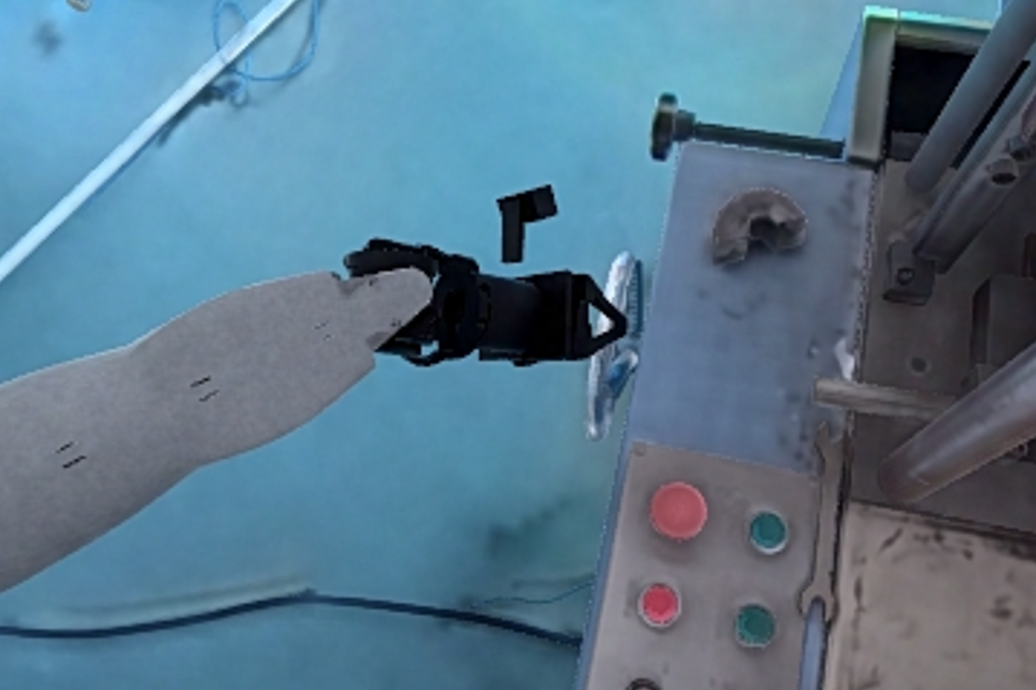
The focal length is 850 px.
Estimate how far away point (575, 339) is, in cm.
65.1
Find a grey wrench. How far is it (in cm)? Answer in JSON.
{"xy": [835, 457], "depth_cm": 62.8}
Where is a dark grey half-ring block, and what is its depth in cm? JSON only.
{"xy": [731, 241], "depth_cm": 66.2}
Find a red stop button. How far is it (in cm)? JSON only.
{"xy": [685, 509], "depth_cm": 59.4}
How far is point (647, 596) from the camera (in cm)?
59.8
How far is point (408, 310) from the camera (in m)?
0.544
